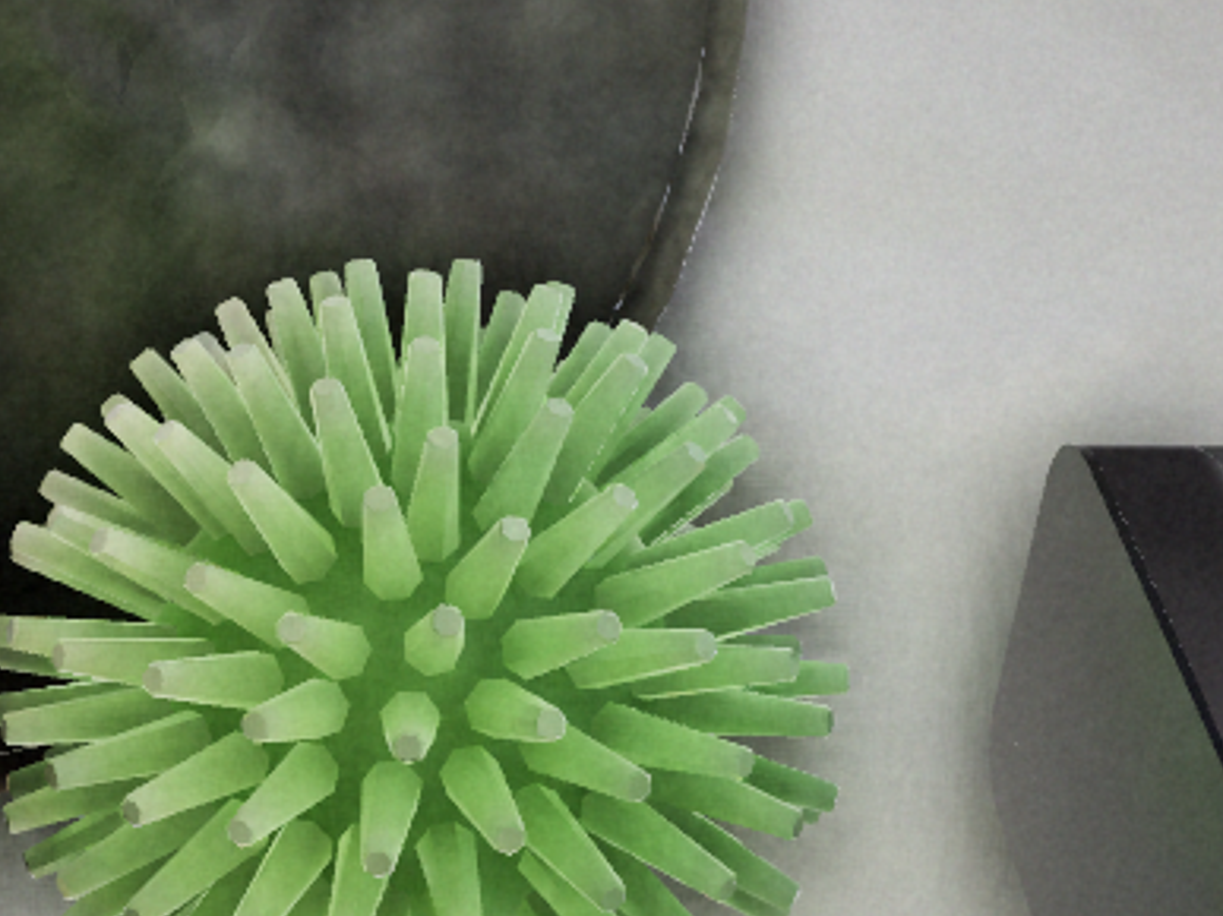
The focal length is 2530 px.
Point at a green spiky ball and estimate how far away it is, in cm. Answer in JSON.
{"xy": [434, 623], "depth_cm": 10.0}
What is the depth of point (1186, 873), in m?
0.099
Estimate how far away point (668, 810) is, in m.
0.113
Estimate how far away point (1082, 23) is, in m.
0.139
